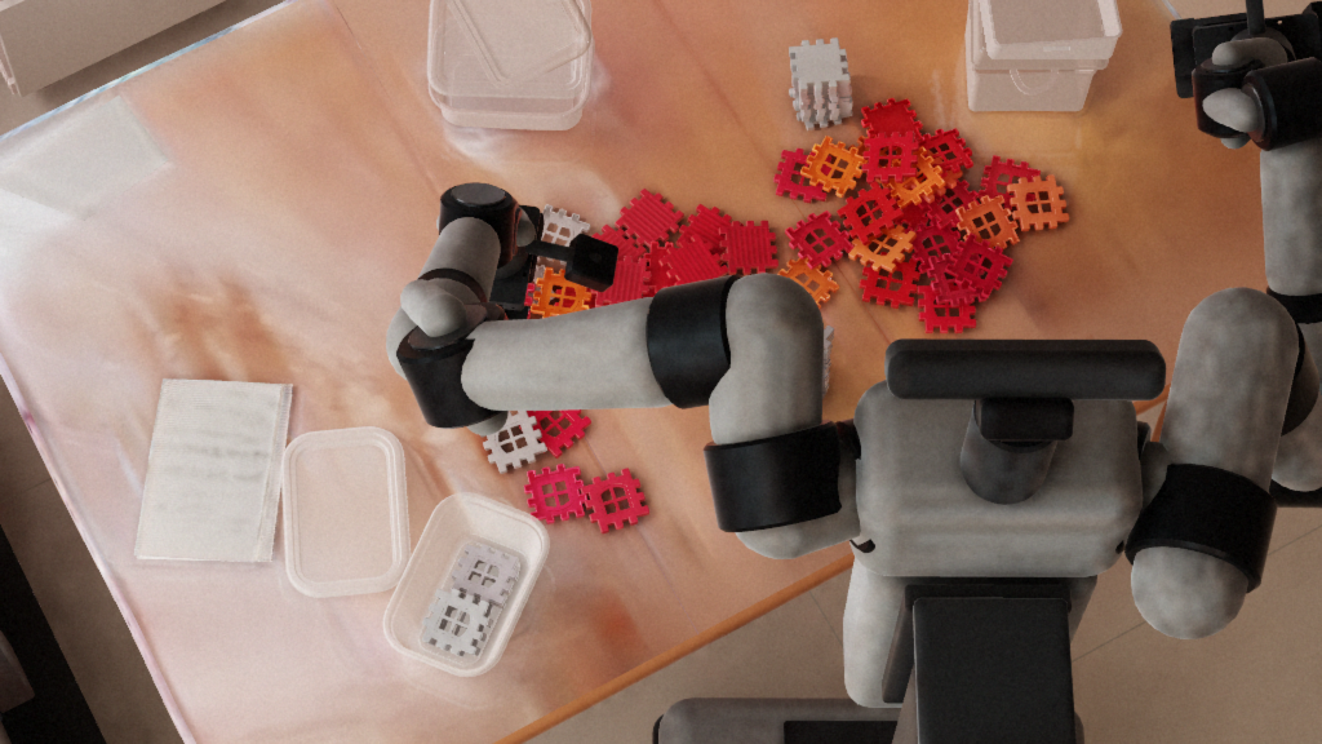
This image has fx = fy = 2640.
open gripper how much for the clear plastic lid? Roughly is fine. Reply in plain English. roughly 11 centimeters
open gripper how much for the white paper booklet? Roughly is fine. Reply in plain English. roughly 12 centimeters
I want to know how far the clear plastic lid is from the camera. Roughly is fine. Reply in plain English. 244 centimeters or so.
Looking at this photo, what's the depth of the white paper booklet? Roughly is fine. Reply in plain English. About 245 centimeters from the camera.
